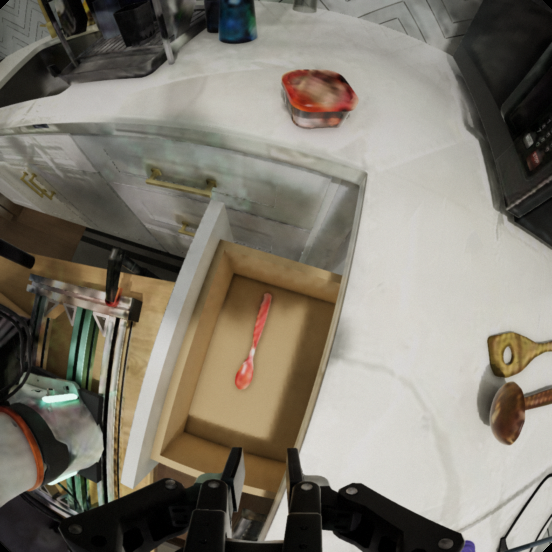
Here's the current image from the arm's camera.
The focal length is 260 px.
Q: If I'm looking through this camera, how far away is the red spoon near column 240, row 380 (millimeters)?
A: About 409 millimeters.
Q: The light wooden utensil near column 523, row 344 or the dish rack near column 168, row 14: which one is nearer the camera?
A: The closer one is the light wooden utensil.
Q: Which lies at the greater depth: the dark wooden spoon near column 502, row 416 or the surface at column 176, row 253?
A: The surface at column 176, row 253 is deeper.
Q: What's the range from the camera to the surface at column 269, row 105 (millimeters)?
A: Estimated at 320 millimeters.
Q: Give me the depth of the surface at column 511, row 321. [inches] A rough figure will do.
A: The surface at column 511, row 321 sits about 10 inches away.
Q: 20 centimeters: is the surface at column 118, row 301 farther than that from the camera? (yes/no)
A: yes
